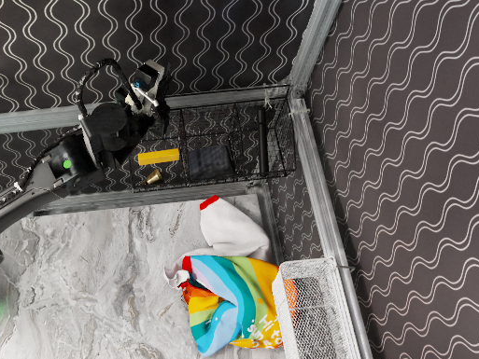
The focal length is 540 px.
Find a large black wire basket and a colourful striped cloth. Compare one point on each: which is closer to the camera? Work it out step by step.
Large black wire basket: pixel (187, 184), depth ≈ 112.6 cm
Colourful striped cloth: pixel (233, 300), depth ≈ 127.0 cm
Comparison: 112.6 < 127.0
Closer to the camera: large black wire basket
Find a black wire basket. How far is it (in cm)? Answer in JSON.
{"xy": [285, 171], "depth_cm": 110.6}
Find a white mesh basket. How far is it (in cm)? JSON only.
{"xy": [276, 286], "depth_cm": 102.0}
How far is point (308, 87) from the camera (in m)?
1.107
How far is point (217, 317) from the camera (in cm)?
129.2
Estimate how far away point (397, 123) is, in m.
0.801
